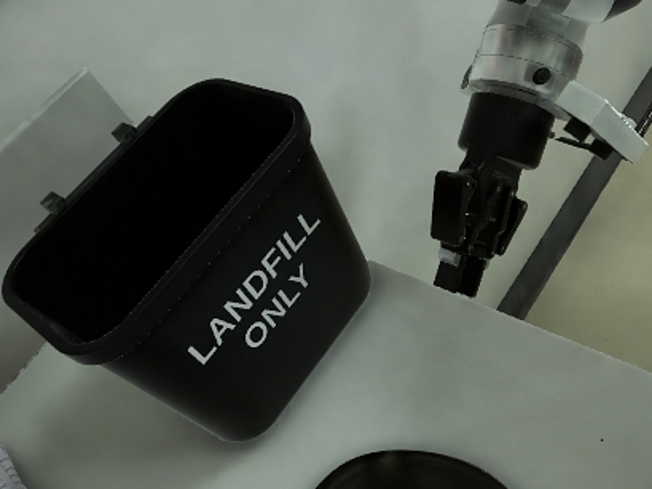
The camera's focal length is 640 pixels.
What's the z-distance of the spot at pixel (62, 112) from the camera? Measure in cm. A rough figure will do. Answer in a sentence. It's about 56 cm away.
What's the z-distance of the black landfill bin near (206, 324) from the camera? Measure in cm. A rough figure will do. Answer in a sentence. It's about 36 cm away.
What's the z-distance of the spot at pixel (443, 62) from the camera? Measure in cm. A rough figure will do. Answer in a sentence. It's about 92 cm away.
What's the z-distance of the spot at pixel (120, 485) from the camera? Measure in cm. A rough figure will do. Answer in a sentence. It's about 47 cm away.
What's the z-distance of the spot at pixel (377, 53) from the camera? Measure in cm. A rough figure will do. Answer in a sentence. It's about 82 cm away.
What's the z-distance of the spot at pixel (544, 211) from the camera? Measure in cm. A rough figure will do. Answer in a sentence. It's about 132 cm away.
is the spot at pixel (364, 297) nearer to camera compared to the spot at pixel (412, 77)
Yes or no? yes
